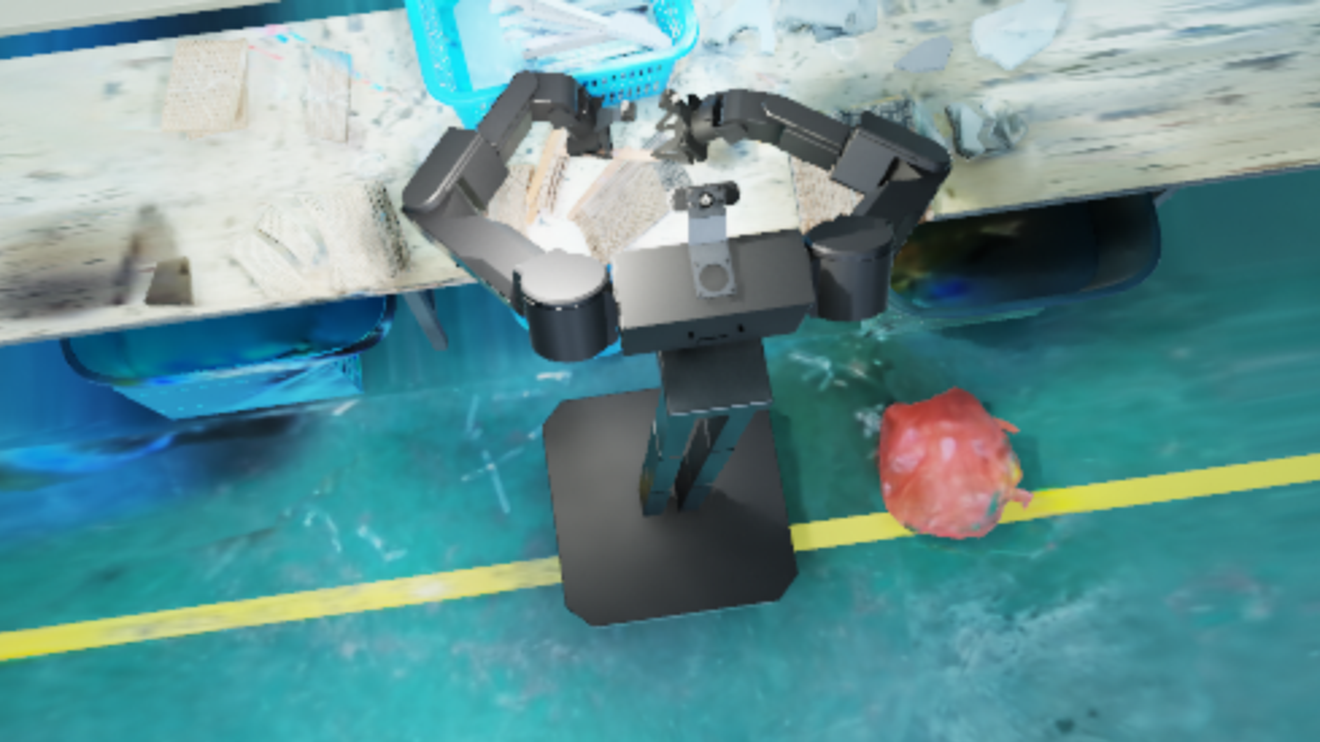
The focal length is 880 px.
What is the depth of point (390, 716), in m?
2.451
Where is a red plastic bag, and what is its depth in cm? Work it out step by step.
Pixel: (973, 470)
Opposite edges: (936, 397), (965, 536)
Size in pixels = √((965 - 936)² + (536 - 397)²) = 142 px
Physical size ≈ 38.9 cm
Depth = focal length × physical size / size in pixels = 880 × 38.9 / 142 = 241.1 cm
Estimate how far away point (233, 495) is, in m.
2.565
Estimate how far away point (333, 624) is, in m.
2.497
